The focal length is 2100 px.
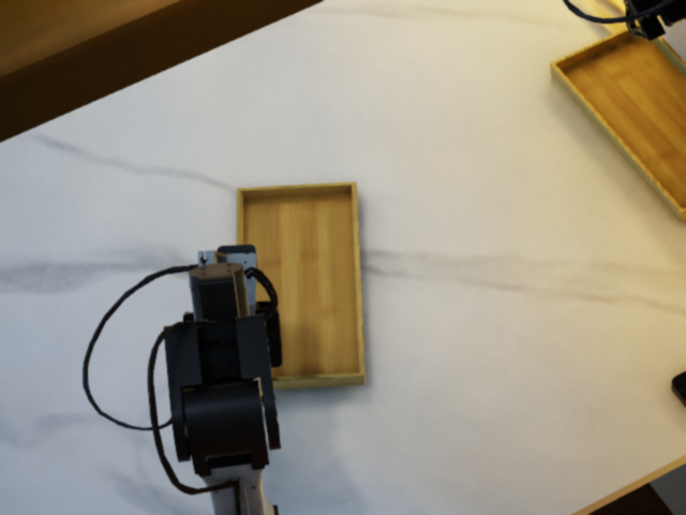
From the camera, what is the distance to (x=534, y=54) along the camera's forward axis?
2.605 m

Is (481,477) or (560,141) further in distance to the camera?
(560,141)

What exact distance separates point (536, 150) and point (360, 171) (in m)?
0.211

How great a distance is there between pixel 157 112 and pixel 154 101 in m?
0.018

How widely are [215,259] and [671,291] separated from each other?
528 millimetres

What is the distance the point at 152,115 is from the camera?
2573 millimetres

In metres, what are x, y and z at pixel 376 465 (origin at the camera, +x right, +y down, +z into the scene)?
(0.036, 0.222, 2.248)

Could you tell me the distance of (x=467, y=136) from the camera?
2.527 m

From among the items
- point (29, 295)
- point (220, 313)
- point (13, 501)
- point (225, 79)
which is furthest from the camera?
point (225, 79)

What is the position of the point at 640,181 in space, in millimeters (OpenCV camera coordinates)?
(349, -89, 2471)

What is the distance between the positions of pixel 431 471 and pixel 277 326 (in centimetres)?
22.5

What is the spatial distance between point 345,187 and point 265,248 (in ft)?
0.403

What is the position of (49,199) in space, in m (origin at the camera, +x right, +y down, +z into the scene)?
(-0.348, -0.069, 2.499)

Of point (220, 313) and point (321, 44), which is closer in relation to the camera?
point (220, 313)

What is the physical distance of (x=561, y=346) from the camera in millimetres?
2332

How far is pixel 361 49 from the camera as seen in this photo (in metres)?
2.624

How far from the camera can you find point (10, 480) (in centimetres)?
225.9

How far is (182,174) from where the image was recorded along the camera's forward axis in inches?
98.92

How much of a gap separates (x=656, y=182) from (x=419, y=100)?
0.316 m

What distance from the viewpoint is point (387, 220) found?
2.454 m

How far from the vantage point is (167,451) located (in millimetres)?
2272

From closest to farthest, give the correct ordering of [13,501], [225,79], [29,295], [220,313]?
1. [220,313]
2. [13,501]
3. [29,295]
4. [225,79]

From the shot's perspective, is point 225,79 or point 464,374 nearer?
point 464,374
